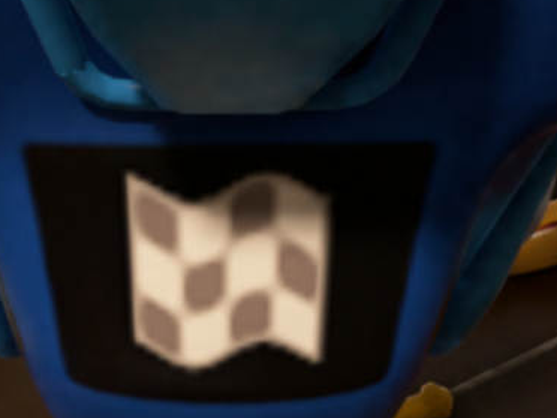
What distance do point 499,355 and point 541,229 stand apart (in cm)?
6.4

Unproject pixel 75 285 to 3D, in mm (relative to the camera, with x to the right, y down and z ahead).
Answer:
(-18, 7, 62)

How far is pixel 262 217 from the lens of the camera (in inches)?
2.36

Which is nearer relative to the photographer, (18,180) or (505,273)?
(18,180)

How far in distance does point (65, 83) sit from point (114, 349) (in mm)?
25

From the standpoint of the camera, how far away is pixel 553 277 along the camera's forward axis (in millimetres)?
358

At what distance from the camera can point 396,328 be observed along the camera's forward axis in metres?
0.067

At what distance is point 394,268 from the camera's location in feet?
0.209

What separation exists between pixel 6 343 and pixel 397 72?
8.0 cm

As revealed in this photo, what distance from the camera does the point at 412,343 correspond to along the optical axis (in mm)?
69

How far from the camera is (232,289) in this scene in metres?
0.062

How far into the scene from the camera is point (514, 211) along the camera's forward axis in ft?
0.302

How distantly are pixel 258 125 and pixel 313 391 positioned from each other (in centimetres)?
2.6

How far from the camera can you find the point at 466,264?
0.099m

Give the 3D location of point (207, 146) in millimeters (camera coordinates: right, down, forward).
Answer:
(-6, -5, 57)
